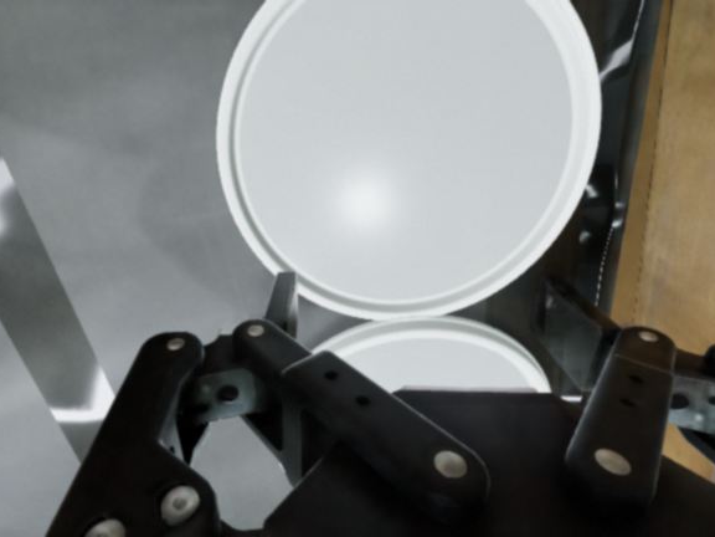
Any idea how far the spot at (395,407) is from the spot at (701,418)?
Options: 171 millimeters | 121 millimeters | 86 millimeters | 61 millimeters
86 millimeters
Does the spot at (212,337) lie farther from the camera than the spot at (395,407)?
Options: Yes | No
Yes
Depth estimate for the spot at (384,527), please.
Options: 63 millimeters | 89 millimeters | 125 millimeters
63 millimeters
Which is closest to the camera between the spot at (67,41) and the spot at (601,214)?
Options: the spot at (67,41) | the spot at (601,214)
the spot at (67,41)
Determine the distance from the spot at (324,531) to the spot at (601,214).
Options: 137 millimeters | 63 millimeters
137 millimeters
